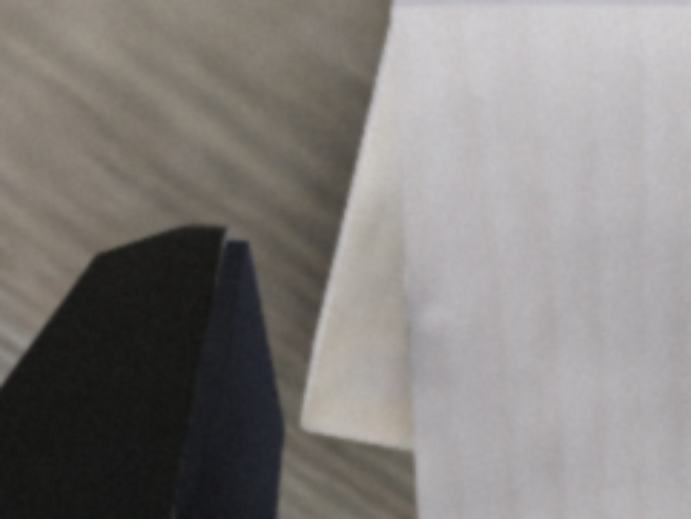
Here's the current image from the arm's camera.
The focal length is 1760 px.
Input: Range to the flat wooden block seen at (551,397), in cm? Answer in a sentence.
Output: The flat wooden block seen at (551,397) lies at roughly 15.3 cm from the camera.
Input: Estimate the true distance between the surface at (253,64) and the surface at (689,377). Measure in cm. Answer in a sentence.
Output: The actual distance between the surface at (253,64) and the surface at (689,377) is close to 5.3 cm.
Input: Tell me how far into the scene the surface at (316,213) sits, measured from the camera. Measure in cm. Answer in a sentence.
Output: In camera coordinates, the surface at (316,213) has a depth of 18.1 cm.
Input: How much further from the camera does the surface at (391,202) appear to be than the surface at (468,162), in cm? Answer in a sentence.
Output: The depth gap between the surface at (468,162) and the farther surface at (391,202) is 2.2 cm.
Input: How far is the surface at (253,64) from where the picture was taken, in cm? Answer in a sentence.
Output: The surface at (253,64) is at a depth of 17.2 cm.
